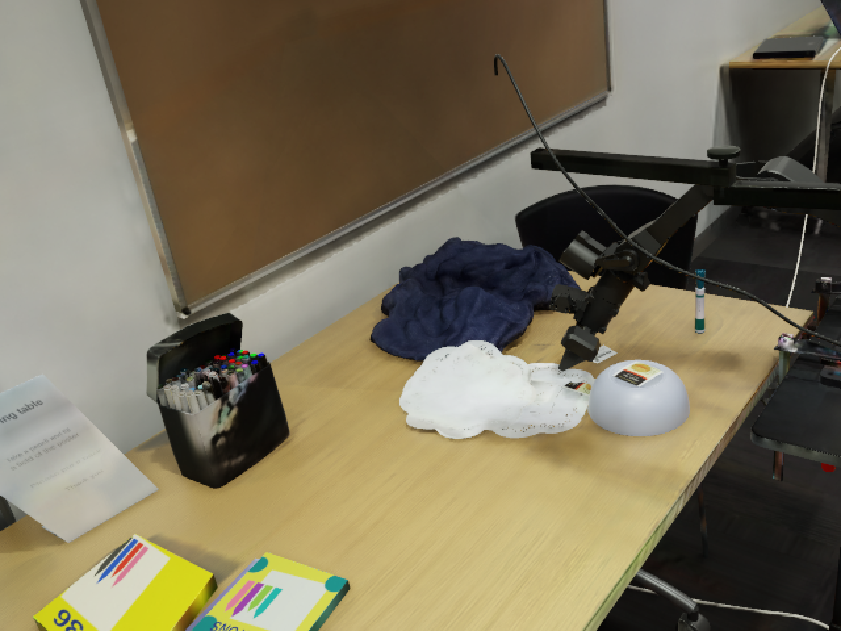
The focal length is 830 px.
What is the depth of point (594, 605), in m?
1.062
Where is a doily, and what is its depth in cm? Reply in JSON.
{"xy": [451, 409], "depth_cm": 150.9}
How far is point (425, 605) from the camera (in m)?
1.102
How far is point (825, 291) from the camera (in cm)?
134.6
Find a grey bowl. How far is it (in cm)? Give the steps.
Position in the image: (655, 405)
Endpoints: (588, 398), (688, 398)
Size in pixels = 688 − 588 = 100 px
Actual size ≈ 16.3 cm
Distance = focal length × actual size / size in pixels = 830 × 16.3 / 100 = 135.3 cm
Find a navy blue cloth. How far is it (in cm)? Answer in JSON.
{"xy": [507, 296], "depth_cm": 187.1}
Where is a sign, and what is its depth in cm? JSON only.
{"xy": [84, 473], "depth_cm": 133.0}
